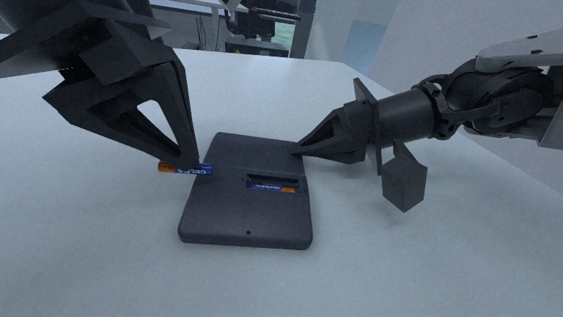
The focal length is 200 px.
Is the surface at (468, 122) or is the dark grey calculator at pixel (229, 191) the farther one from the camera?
The surface at (468, 122).
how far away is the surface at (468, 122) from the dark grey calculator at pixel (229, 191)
26.4 centimeters.
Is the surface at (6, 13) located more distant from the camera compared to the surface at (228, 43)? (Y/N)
N.
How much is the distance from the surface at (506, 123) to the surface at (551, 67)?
7.1 centimeters.
